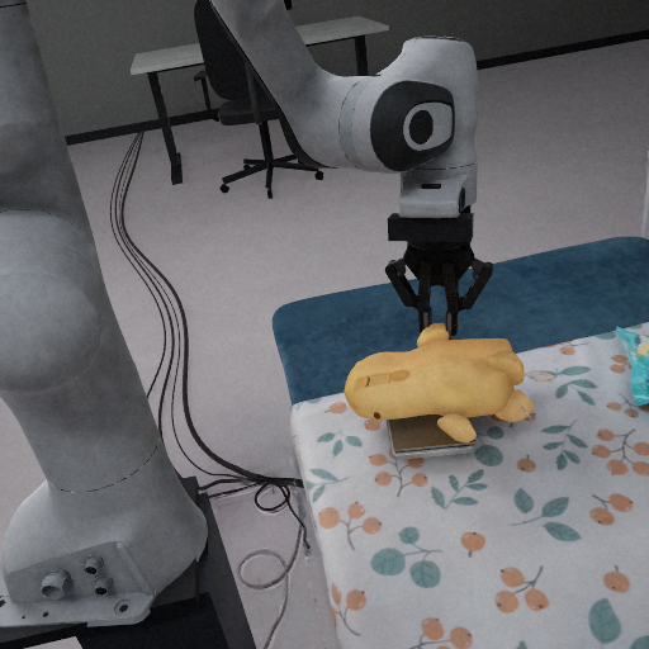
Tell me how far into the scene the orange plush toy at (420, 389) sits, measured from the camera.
72.5 centimetres
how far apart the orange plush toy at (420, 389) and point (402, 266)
16.3 centimetres
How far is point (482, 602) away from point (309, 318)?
57.8 centimetres
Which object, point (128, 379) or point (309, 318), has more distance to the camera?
point (309, 318)
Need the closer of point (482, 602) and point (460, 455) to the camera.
point (482, 602)
